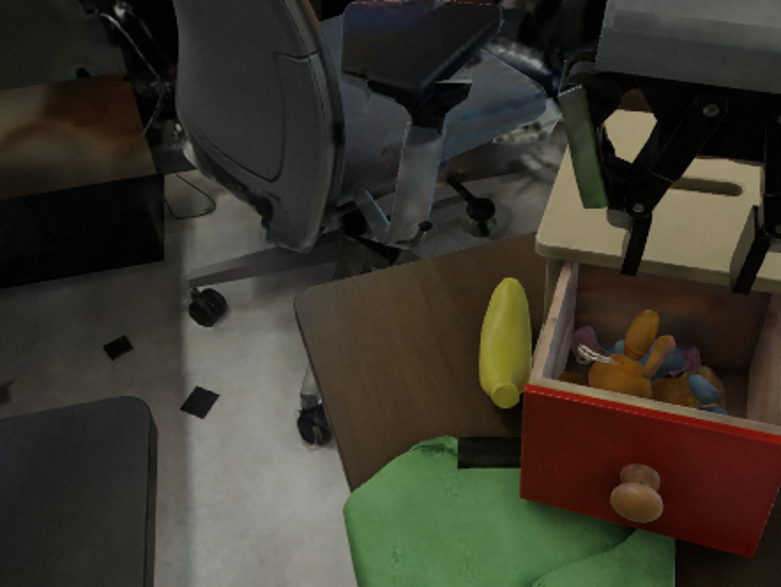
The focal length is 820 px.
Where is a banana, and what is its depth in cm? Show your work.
Position in the image: (515, 361)
Edge pixels: (480, 343), (531, 343)
Size in pixels = 531 − 480 = 51 px
Actual size ≈ 3.2 cm
Depth = focal length × actual size / size in pixels = 820 × 3.2 / 51 = 51.5 cm
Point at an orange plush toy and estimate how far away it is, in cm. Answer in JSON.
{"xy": [624, 381], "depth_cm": 41.4}
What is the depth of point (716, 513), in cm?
38.9
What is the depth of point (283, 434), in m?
1.377
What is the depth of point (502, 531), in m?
0.434
